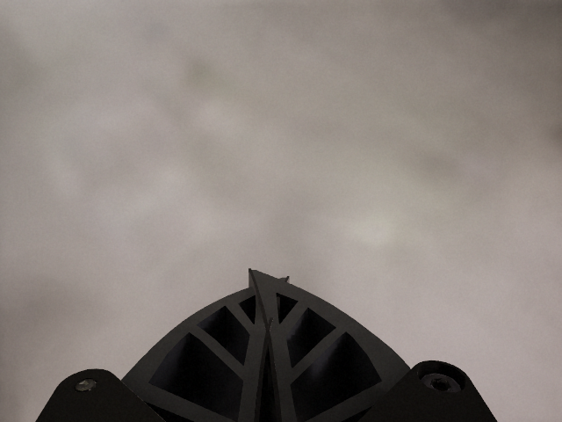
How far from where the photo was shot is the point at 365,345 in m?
0.081

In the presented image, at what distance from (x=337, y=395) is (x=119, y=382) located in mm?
43

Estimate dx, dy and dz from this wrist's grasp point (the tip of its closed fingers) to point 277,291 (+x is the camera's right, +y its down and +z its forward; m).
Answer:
(0.003, -0.004, -0.018)

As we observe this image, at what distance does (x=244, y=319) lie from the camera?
9.1cm

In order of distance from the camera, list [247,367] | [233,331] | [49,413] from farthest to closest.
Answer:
[233,331], [247,367], [49,413]

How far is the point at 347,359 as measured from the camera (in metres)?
0.086

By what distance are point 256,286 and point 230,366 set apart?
34 millimetres

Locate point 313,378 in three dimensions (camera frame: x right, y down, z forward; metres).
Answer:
(0.005, 0.027, 0.077)

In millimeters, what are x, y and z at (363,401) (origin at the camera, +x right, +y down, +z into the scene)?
(12, 27, 68)

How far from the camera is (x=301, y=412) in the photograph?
0.250 ft

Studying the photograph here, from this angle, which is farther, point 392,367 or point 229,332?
point 229,332

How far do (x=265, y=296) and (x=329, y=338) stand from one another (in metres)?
0.023

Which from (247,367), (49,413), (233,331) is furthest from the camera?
(233,331)

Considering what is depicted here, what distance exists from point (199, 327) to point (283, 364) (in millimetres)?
21

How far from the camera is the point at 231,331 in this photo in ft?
0.319

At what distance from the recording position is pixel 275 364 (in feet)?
0.248

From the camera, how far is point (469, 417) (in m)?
0.054

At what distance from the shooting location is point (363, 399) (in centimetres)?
6.8

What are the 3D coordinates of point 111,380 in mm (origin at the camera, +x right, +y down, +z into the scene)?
(-22, 22, 61)

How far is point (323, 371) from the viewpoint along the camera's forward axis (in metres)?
0.080

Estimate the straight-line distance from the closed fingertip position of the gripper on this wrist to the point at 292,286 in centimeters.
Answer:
1.7

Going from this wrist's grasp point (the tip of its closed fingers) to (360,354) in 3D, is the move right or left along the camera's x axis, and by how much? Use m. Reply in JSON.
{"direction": "right", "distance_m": 0.017}

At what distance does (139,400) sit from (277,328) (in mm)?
34

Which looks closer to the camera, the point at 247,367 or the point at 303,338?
the point at 247,367

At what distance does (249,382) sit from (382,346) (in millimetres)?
24

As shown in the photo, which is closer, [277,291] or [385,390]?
[385,390]
